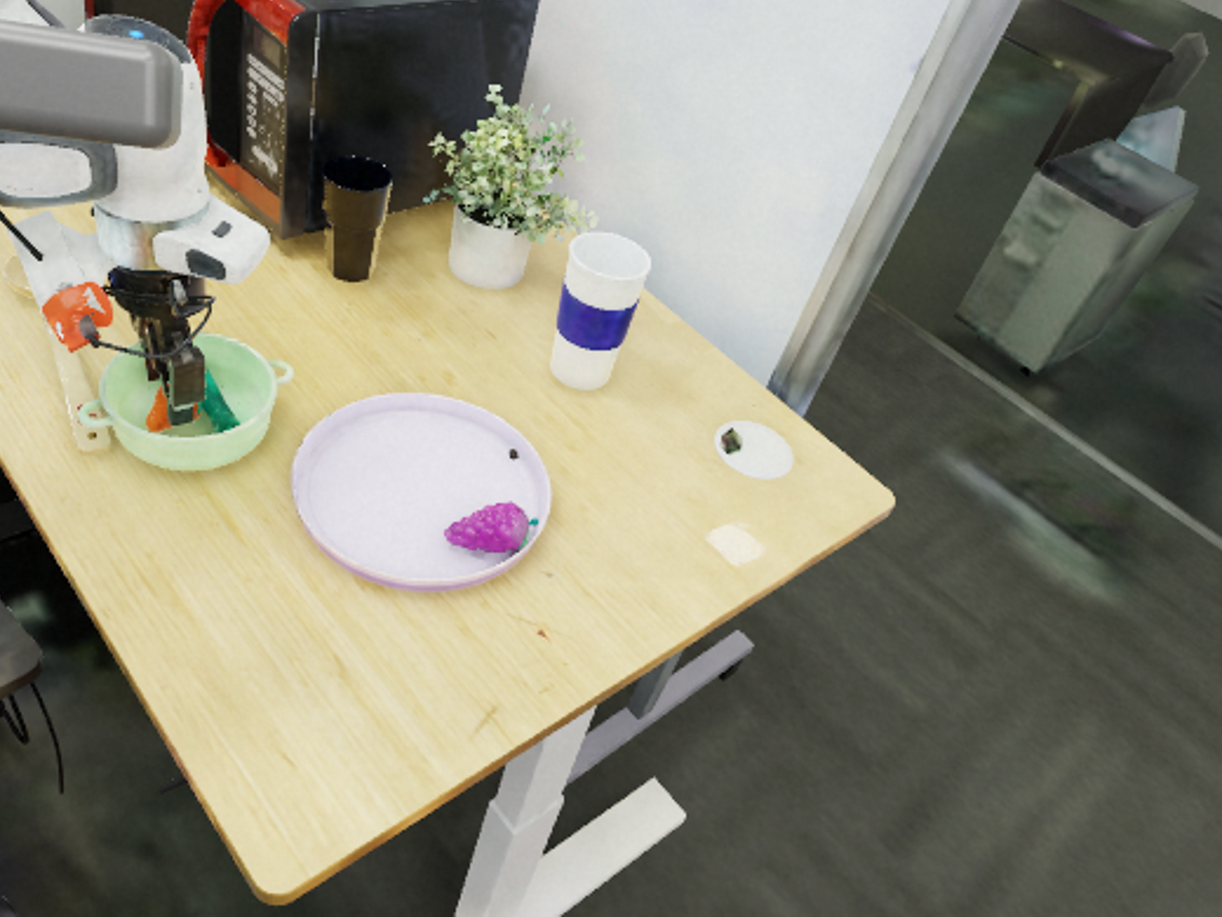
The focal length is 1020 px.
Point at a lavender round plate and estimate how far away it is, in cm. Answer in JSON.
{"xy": [395, 478], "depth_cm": 99.7}
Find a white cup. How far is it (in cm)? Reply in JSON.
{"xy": [609, 269], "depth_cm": 113.0}
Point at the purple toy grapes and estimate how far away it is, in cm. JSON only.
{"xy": [471, 534], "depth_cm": 93.3}
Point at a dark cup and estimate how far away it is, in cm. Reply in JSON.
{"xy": [358, 245], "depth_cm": 117.3}
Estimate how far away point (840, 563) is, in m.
2.23
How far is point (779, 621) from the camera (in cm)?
206.8
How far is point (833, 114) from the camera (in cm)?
112.3
